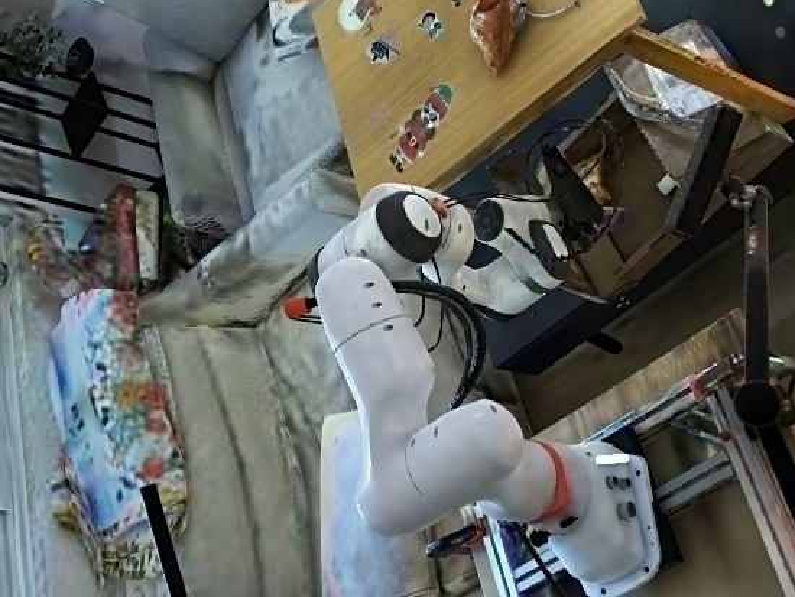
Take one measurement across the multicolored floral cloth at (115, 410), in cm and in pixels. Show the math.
Actual span ~ 70.9 cm
Edges: (100, 289), (138, 580)
Apparent span = sqrt((138 - 100)**2 + (580 - 289)**2) = 293 px
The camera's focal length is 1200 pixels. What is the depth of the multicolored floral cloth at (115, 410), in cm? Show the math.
Distance from the camera = focal length * actual span / apparent span = 1200 * 70.9 / 293 = 290.4 cm
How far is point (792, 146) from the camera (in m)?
2.12
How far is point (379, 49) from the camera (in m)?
2.11
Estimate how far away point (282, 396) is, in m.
3.11
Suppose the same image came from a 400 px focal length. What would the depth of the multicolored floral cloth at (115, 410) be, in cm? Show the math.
Distance from the camera = focal length * actual span / apparent span = 400 * 70.9 / 293 = 96.8 cm
